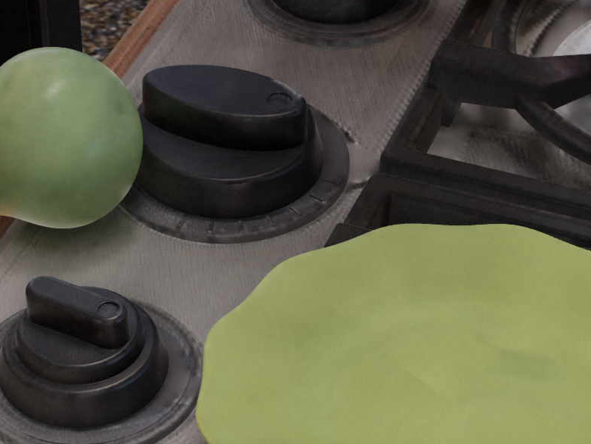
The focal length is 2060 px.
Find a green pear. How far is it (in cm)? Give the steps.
Pixel: (35, 116)
Opposite edges: (21, 219), (42, 47)
Apparent size = sqrt((42 - 21)^2 + (219 - 47)^2) = 173 px
Actual size: about 3.9 cm
Distance from the camera = focal length * actual size / apparent size = 2060 * 3.9 / 173 = 46.4 cm
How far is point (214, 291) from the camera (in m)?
0.458
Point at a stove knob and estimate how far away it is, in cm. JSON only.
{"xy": [212, 148], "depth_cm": 48.0}
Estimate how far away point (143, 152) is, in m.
0.480
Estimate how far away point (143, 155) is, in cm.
48.0
